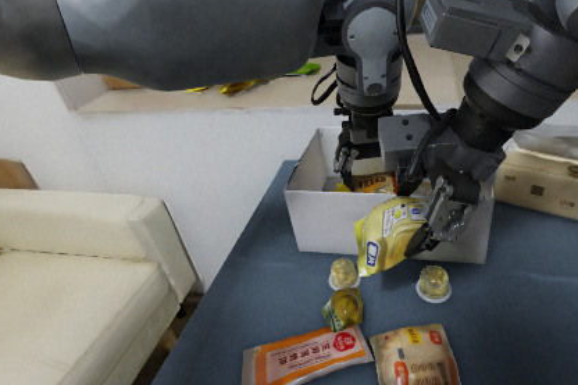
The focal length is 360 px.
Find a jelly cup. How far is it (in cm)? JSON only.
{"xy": [434, 275], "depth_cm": 48.2}
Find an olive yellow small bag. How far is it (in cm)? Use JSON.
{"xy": [343, 302], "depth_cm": 46.2}
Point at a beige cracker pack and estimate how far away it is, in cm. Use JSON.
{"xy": [418, 366], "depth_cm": 40.4}
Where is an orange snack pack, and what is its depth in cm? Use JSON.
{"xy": [335, 350], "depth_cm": 42.7}
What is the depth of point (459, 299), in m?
0.487
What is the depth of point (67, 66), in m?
0.228
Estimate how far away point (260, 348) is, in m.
0.449
